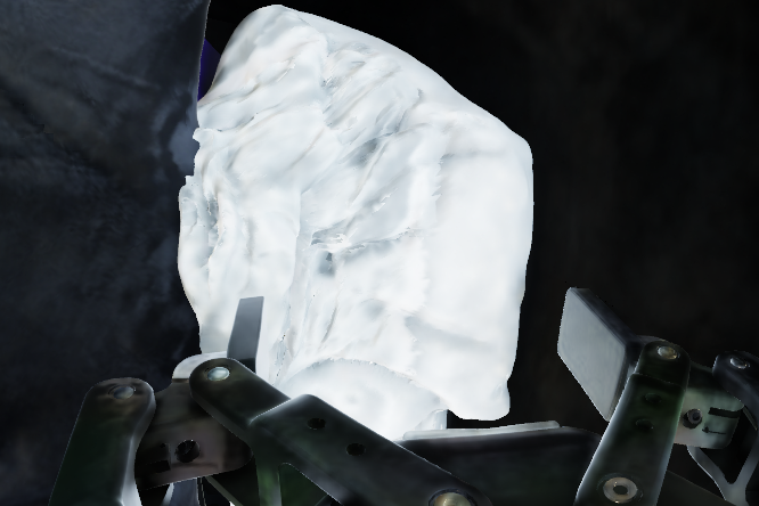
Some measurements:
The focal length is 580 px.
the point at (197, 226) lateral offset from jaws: 0.064 m left
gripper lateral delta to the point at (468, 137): 0.017 m right
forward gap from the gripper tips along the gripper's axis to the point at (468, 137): 0.014 m
